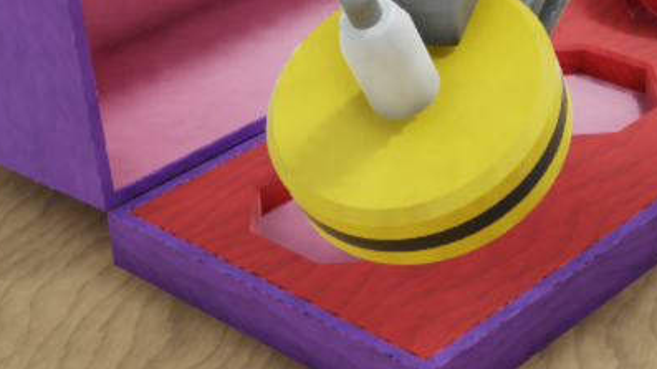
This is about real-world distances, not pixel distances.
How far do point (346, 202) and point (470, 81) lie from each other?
21 mm

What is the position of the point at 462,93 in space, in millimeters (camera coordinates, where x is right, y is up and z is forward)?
(16, 11, 195)

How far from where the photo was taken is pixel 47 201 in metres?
0.463

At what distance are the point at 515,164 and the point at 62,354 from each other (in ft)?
0.755

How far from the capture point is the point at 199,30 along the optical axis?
1.696ft

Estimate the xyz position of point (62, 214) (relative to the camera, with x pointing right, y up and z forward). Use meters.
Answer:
(-0.073, -0.008, 0.456)

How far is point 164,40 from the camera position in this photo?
51.2 centimetres

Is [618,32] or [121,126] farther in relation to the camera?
[618,32]

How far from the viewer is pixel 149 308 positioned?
0.412 m

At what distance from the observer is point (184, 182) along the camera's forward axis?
434mm

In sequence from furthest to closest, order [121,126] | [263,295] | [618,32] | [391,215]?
1. [618,32]
2. [121,126]
3. [263,295]
4. [391,215]

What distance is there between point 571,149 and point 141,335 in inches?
4.92

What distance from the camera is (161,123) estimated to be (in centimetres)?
45.9

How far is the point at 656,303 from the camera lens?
0.400 metres

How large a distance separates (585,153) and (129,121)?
0.417 ft

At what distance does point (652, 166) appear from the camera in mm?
427

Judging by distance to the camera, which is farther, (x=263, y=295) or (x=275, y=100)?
(x=263, y=295)
